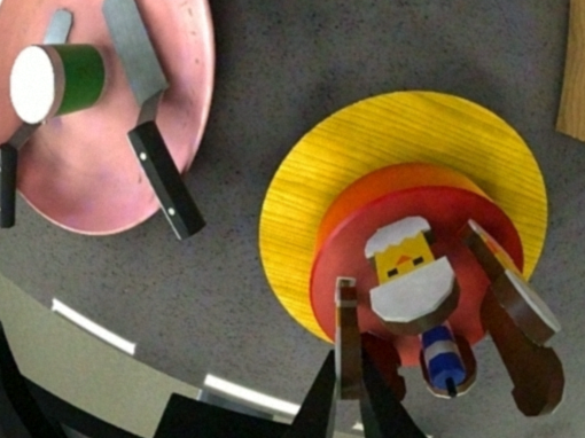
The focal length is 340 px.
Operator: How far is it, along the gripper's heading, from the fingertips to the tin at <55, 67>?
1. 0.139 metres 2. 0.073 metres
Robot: 2
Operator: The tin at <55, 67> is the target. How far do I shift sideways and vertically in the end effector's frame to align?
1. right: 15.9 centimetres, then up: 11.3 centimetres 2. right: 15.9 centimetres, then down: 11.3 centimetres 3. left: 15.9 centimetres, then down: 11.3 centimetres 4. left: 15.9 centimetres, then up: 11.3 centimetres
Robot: 4
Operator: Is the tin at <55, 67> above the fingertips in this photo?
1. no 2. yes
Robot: 2
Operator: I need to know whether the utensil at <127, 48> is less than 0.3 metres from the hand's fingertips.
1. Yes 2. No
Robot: 1
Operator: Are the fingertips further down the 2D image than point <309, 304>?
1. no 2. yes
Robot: 2
